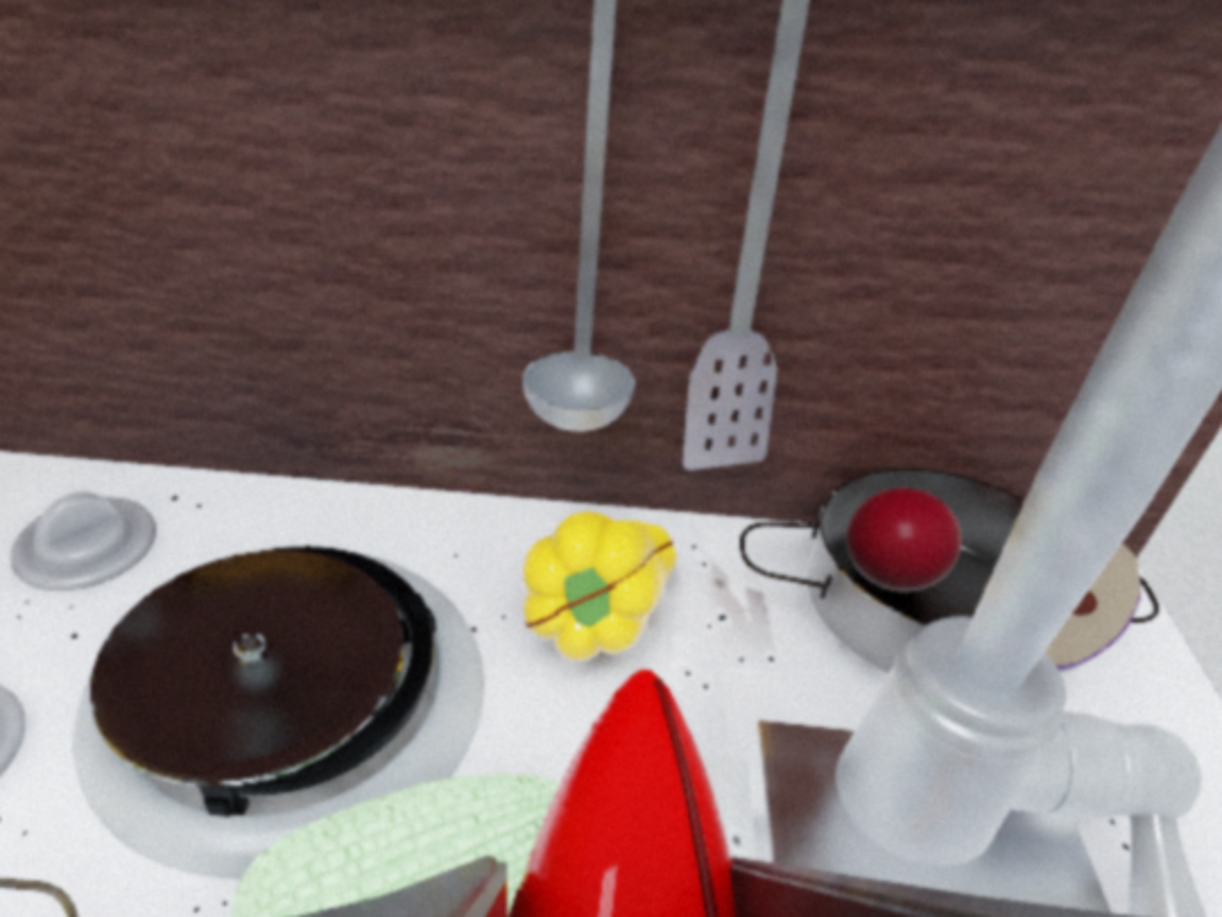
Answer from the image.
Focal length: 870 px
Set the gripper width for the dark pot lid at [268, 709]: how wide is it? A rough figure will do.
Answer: Roughly 9 cm.
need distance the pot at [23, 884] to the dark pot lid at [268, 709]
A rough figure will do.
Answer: Roughly 10 cm.
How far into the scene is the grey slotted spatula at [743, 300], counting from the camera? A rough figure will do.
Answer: Roughly 28 cm.
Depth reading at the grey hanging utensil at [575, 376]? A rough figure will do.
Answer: Roughly 32 cm.
